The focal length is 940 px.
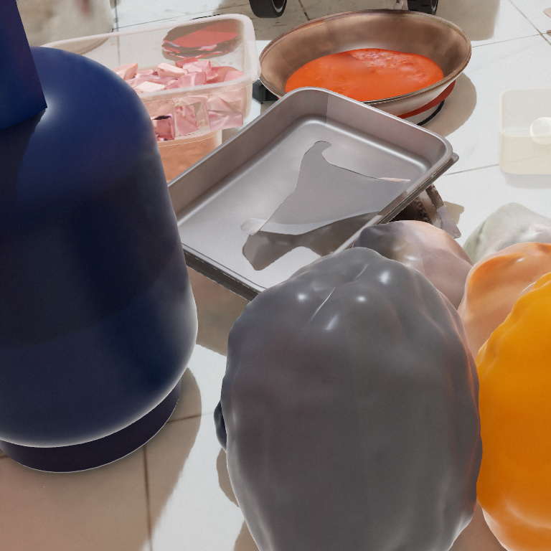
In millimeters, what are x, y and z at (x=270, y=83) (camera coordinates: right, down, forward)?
(-9, -318, 1562)

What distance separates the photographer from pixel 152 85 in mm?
1484

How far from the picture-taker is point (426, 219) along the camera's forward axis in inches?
53.72

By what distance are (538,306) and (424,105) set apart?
32.43 inches

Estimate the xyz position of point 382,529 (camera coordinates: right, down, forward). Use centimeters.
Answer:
(9.2, 21.9, 81.1)

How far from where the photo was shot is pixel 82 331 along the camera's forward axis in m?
0.913

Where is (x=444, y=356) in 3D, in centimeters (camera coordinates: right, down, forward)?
(13.8, 6.7, 77.2)

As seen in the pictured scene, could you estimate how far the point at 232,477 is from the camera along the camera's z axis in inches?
33.12

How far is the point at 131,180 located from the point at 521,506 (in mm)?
458

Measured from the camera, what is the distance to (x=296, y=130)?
1.425 m

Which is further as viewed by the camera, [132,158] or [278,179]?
[278,179]

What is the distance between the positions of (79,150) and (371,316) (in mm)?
306

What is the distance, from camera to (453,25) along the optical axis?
5.433 feet

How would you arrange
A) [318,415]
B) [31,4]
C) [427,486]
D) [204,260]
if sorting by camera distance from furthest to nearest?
1. [31,4]
2. [204,260]
3. [427,486]
4. [318,415]

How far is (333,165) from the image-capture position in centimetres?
119.0

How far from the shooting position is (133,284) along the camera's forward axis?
929mm

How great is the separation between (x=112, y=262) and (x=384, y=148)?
609 millimetres

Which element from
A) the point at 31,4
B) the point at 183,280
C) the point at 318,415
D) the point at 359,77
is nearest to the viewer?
the point at 318,415

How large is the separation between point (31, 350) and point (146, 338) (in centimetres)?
12.1

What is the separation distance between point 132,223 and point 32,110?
0.459ft

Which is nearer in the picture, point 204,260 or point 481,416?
point 481,416

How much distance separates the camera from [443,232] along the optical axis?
3.645ft

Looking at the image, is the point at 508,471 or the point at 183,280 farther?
the point at 183,280
